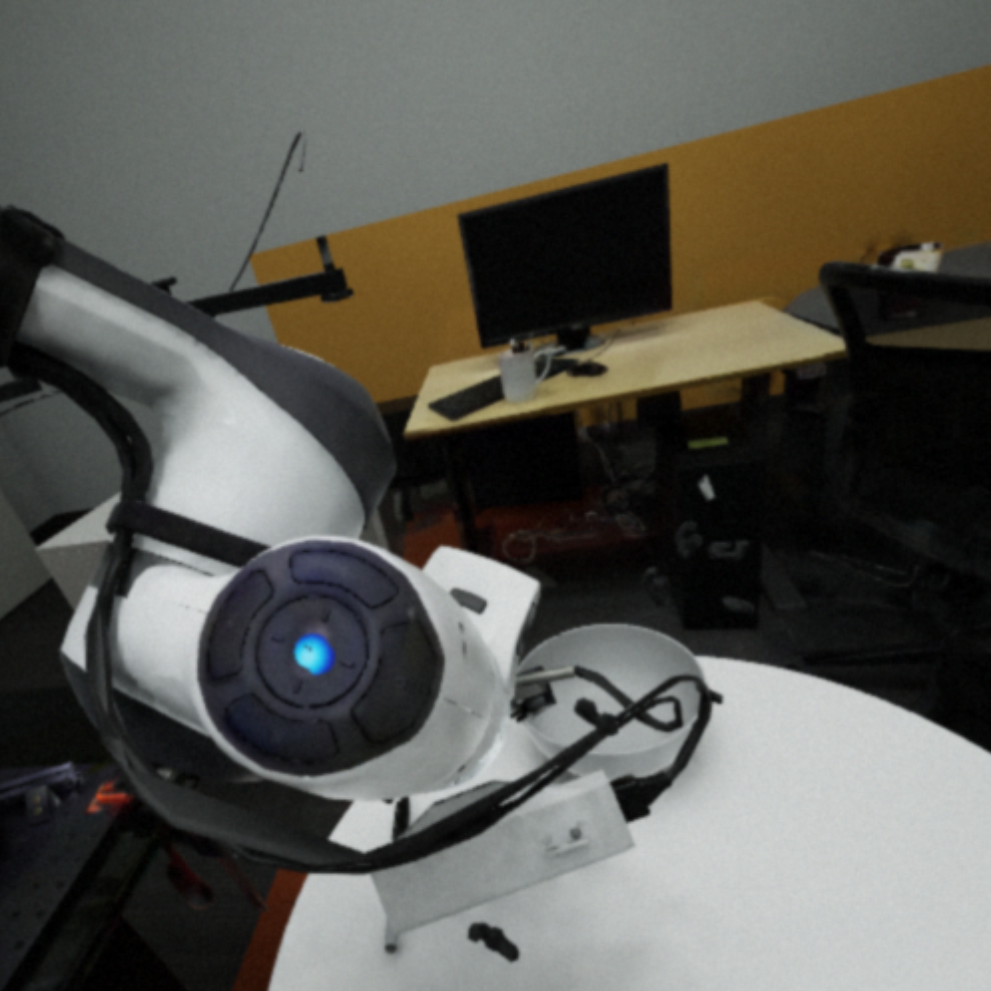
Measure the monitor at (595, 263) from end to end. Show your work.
Real span ~ 60.1 cm
Endpoints: (470, 293), (669, 246)
Span in pixels = sqrt((669 - 470)**2 + (293 - 246)**2) = 204 px
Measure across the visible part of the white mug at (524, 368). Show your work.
Real span ~ 13.6 cm
Endpoints: (524, 347), (524, 402)
Span in pixels = 402 - 347 = 55 px
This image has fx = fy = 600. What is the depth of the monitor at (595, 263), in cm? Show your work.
Depth = focal length * real span / span in pixels = 600 * 60.1 / 204 = 176.8 cm
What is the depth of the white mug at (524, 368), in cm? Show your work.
Depth = focal length * real span / span in pixels = 600 * 13.6 / 55 = 148.4 cm
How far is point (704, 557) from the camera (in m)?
1.633
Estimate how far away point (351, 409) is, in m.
0.250
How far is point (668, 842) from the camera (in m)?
0.478
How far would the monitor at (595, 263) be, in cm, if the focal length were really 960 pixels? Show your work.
Depth = focal length * real span / span in pixels = 960 * 60.1 / 204 = 282.8 cm
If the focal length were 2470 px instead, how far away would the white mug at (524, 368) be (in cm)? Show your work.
Depth = focal length * real span / span in pixels = 2470 * 13.6 / 55 = 610.8 cm
